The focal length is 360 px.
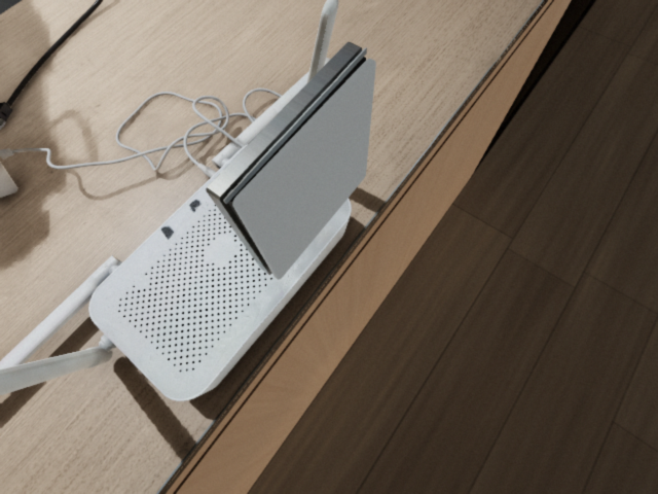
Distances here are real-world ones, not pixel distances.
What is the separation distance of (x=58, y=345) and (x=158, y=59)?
32.4cm

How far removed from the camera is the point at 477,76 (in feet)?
1.269

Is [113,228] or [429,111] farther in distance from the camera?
[429,111]

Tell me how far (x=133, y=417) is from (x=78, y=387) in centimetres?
5.2

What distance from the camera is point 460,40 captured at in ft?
1.341

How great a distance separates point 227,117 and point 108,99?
0.503ft

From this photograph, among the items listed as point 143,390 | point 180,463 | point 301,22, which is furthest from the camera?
point 301,22

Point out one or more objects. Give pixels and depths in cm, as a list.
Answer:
- black cable (38,63): 41.5 cm
- white adapter cord (47,160): 32.5 cm

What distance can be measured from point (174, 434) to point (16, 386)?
0.125 metres

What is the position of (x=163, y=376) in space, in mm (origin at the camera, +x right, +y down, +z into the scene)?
(-112, 88, 245)

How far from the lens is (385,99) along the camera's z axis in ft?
1.247

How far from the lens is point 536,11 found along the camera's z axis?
42.2cm

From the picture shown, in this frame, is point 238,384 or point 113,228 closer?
point 238,384

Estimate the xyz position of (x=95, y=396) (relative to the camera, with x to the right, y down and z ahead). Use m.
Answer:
(-0.180, 0.115, 0.278)

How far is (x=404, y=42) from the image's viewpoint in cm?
41.1

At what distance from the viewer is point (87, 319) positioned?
30.2 centimetres

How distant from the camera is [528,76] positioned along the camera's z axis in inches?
33.25

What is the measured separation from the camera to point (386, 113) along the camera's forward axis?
373 mm
